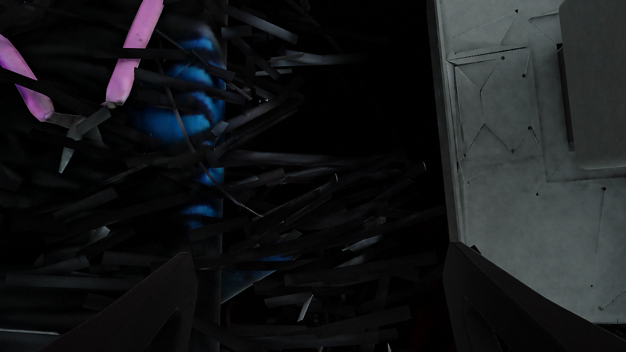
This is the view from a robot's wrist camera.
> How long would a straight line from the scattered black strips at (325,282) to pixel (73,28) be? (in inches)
10.2 inches
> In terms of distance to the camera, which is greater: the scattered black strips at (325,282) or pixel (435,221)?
pixel (435,221)
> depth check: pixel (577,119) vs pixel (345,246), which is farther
pixel (345,246)
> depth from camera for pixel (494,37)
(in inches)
18.7 inches
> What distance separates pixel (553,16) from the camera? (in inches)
18.2 inches
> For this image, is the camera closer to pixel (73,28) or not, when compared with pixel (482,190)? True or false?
true
